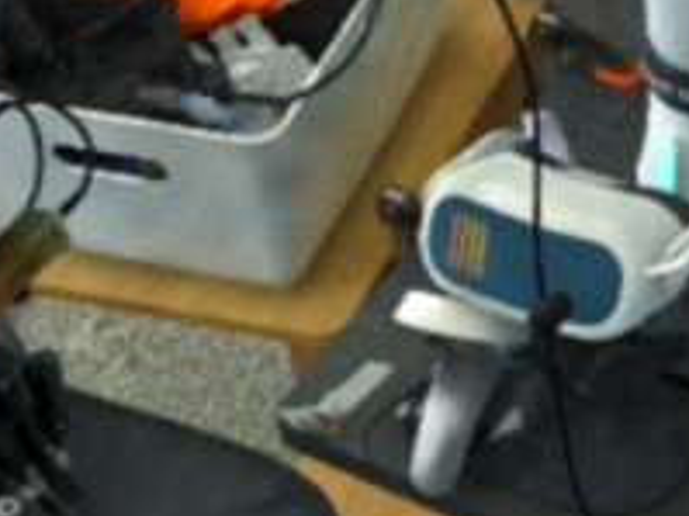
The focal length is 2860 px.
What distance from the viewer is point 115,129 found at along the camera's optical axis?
2164 millimetres

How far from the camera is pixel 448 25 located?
246.1cm

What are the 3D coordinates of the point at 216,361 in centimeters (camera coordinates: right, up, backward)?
(-14.0, -11.4, -314.9)

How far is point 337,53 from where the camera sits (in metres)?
2.20

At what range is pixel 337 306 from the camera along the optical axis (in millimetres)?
2212

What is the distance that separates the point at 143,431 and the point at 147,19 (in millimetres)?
486

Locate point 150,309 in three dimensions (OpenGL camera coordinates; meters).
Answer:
(-0.151, -0.041, -2.242)

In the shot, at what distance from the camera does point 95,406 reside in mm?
2049

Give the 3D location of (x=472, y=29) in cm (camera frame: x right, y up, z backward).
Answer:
(11.0, 19.5, -245.4)

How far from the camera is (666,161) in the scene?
201.4 centimetres

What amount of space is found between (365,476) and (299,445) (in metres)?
0.06

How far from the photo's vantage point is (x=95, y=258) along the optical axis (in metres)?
2.29

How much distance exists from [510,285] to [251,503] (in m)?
0.26

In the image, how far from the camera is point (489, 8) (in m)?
2.47

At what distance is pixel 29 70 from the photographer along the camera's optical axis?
2306 millimetres

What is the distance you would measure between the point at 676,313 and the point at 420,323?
24.0 cm
